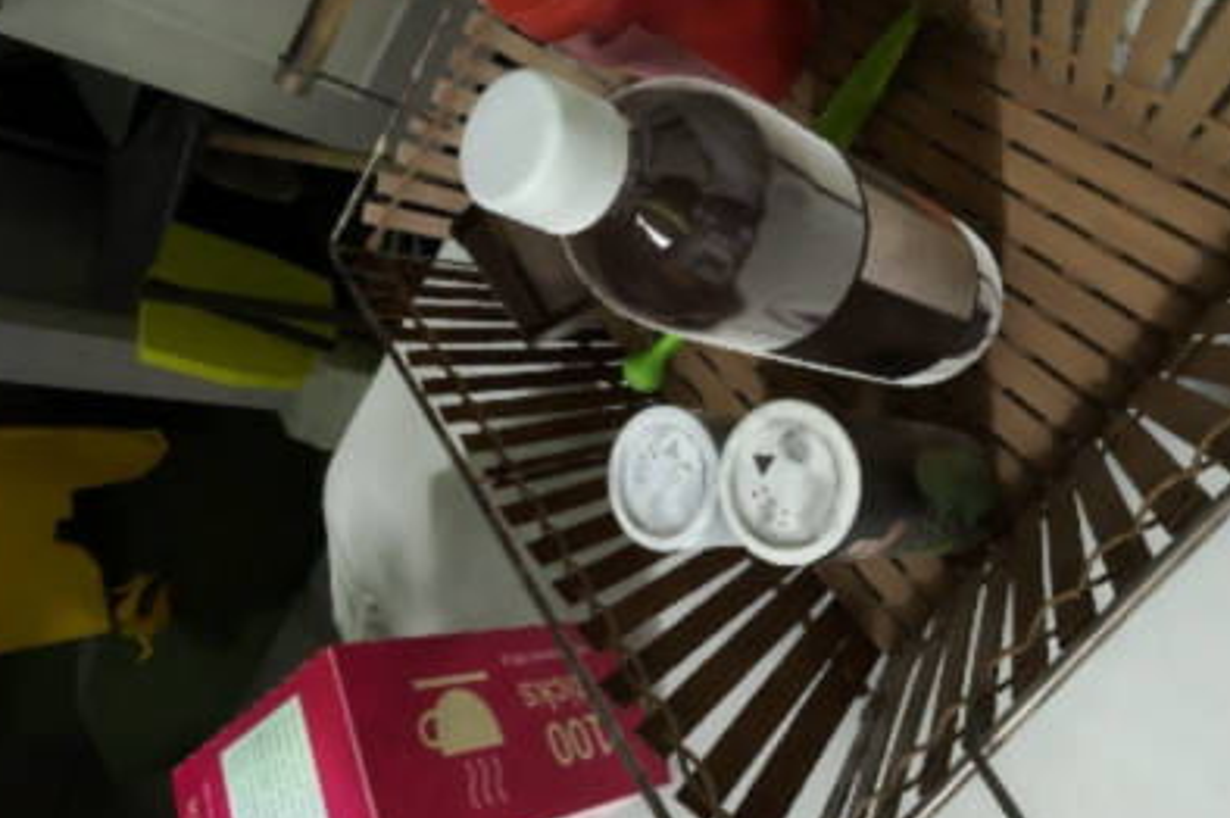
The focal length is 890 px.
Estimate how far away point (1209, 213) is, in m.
0.247
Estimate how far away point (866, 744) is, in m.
0.254
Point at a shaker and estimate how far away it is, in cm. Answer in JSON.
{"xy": [794, 469], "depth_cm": 22.6}
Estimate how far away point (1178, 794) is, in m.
0.236
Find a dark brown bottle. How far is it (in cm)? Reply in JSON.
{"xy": [806, 220], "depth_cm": 19.3}
